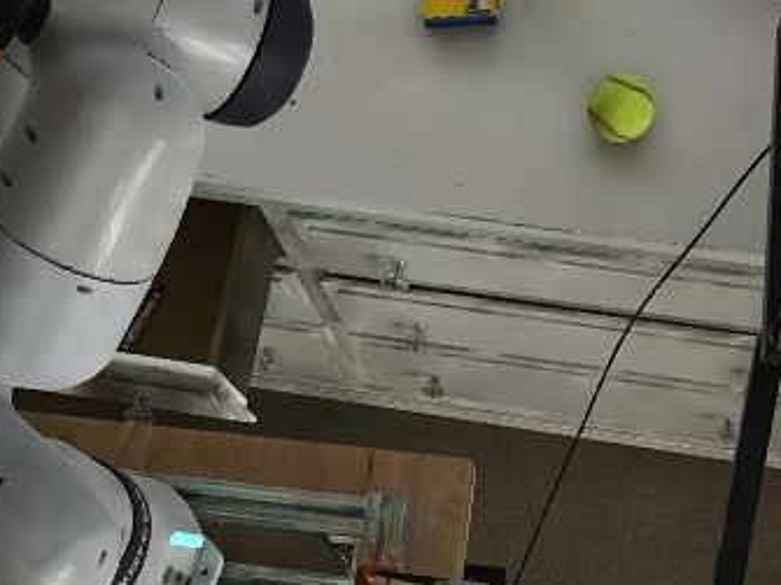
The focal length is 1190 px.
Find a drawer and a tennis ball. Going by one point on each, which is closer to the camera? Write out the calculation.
Drawer: at (346, 250), depth ≈ 131.8 cm
Tennis ball: at (632, 108), depth ≈ 109.0 cm
Comparison: 109.0 < 131.8
Answer: tennis ball
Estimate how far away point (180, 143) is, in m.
0.65
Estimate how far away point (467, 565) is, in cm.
184.4
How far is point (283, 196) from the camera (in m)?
1.17
